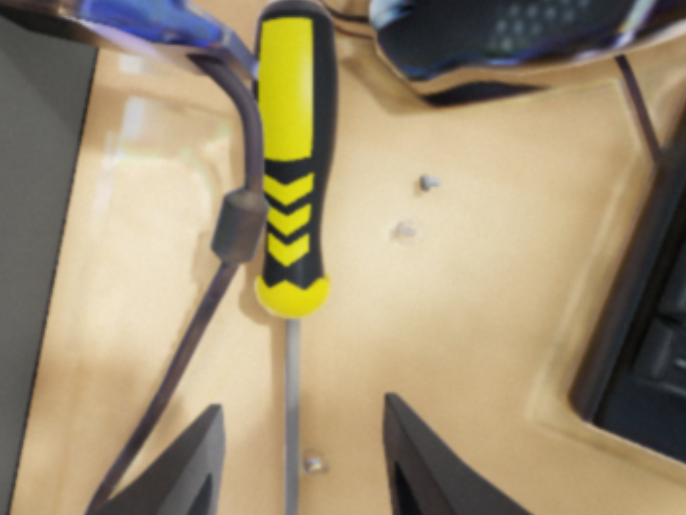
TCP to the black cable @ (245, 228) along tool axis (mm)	29
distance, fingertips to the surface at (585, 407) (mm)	86
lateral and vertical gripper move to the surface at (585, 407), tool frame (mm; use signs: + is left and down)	[-84, +11]
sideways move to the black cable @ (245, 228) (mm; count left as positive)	+17
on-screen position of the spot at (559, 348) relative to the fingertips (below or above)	above
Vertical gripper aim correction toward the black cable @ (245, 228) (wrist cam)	up
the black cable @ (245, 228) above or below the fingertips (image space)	above
